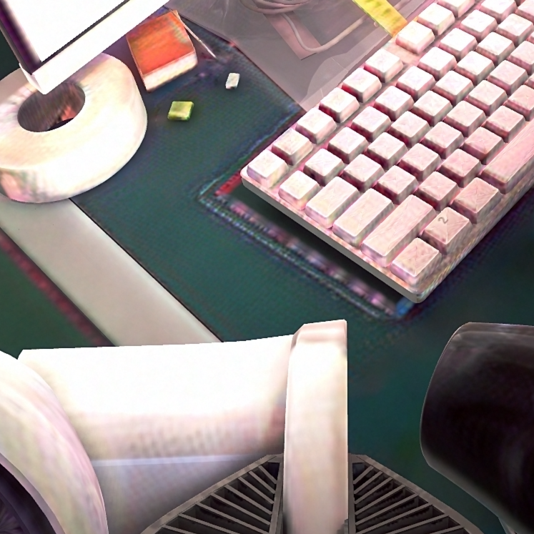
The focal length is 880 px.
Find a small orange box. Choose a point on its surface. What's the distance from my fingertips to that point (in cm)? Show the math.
Where the fingertips would meet: pixel (317, 511), depth: about 17.6 cm
Small orange box: pixel (164, 41), depth: about 54.7 cm
Forward = object depth - fingertip depth = 54.7 - 17.6 = 37.1 cm
Right of the fingertips: about -10.4 cm
Down from the fingertips: about -19.2 cm
Straight-line distance = sqrt(forward^2 + right^2 + down^2) = sqrt(37.1^2 + (-10.4)^2 + (-19.2)^2) = 43.0 cm
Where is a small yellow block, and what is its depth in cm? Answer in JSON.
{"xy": [178, 110], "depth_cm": 52.8}
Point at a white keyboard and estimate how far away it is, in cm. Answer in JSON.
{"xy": [427, 146], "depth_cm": 45.9}
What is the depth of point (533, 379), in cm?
28.5
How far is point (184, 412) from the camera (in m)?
0.185
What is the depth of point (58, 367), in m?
0.197
